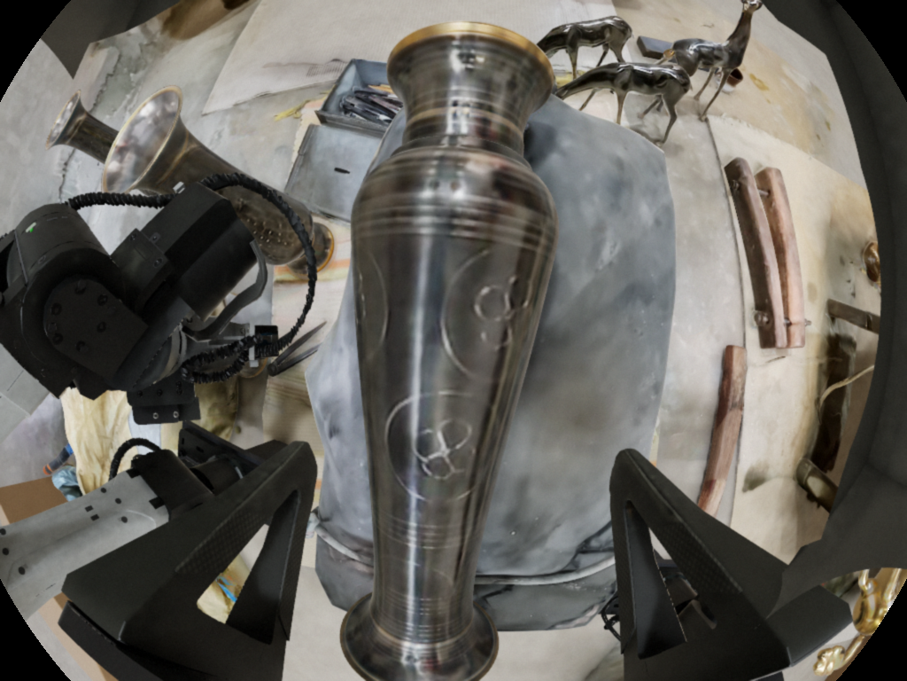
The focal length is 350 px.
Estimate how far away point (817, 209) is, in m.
0.426
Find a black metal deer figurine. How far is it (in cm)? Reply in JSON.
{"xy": [686, 52], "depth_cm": 32.3}
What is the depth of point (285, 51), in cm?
54.4
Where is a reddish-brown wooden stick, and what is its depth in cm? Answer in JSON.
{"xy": [728, 442], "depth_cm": 40.7}
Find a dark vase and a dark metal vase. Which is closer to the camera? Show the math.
Dark vase: pixel (109, 139), depth: about 31.0 cm
Dark metal vase: pixel (460, 198), depth: about 11.0 cm
Compare the depths: 11.0 < 31.0
Answer: dark metal vase
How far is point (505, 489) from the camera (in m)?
0.188
